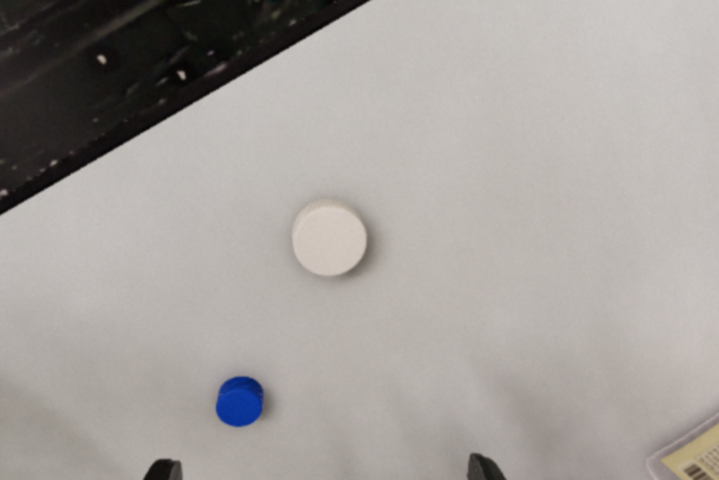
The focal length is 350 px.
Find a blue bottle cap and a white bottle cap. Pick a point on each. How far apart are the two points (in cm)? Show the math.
Blue bottle cap: pixel (237, 399), depth: about 22.6 cm
White bottle cap: pixel (319, 240), depth: about 19.8 cm
Offset across the image: about 11.7 cm
Depth offset = 22.6 - 19.8 = 2.8 cm
Straight-line distance = sqrt(offset across the image^2 + depth offset^2) = sqrt(11.7^2 + 2.8^2) = 12.0 cm
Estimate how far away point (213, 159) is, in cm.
19.6
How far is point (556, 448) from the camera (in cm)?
28.1
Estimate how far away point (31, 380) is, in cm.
22.3
